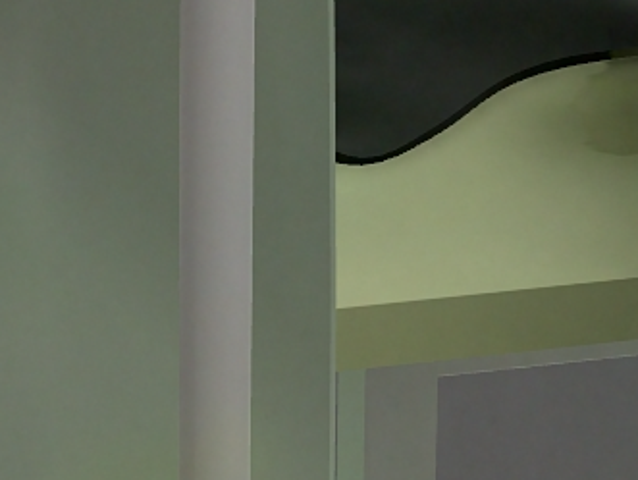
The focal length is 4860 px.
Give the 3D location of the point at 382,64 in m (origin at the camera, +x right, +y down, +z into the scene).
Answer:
(0.027, -0.074, 2.053)

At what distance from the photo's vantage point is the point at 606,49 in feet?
6.937

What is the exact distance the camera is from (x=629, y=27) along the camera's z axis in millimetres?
2136

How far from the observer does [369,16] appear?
82.58 inches

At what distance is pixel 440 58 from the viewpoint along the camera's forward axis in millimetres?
2073

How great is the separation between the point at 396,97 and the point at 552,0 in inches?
5.91

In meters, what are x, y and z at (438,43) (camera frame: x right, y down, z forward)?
(0.051, -0.084, 2.088)

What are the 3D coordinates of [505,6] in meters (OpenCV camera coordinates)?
(0.082, -0.102, 2.131)

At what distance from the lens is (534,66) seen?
208.7 cm

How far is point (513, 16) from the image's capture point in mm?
2124

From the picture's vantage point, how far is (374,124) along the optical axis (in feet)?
6.542

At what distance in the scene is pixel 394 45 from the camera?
2075mm

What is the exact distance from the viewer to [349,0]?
6.917 feet
